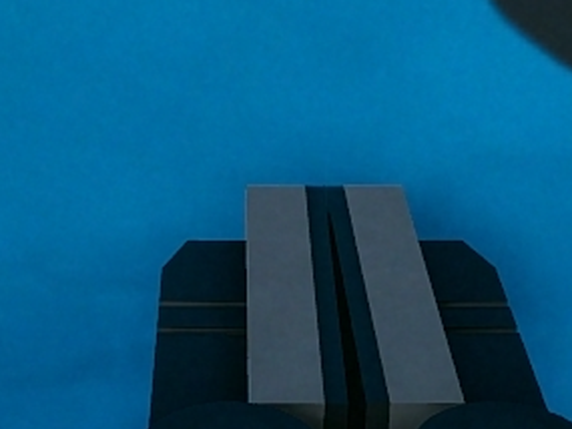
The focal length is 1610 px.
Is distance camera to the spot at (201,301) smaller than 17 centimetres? yes
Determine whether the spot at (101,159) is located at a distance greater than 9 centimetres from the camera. yes
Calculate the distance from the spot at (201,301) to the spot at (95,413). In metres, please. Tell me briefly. Taking depth into account, the spot at (201,301) and the spot at (95,413) are 0.058 metres apart.
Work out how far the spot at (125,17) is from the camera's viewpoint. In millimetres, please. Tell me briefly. Looking through the camera, the spot at (125,17) is about 163 millimetres away.
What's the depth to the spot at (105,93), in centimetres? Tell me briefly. From where the picture was taken, the spot at (105,93) is about 16.6 centimetres away.
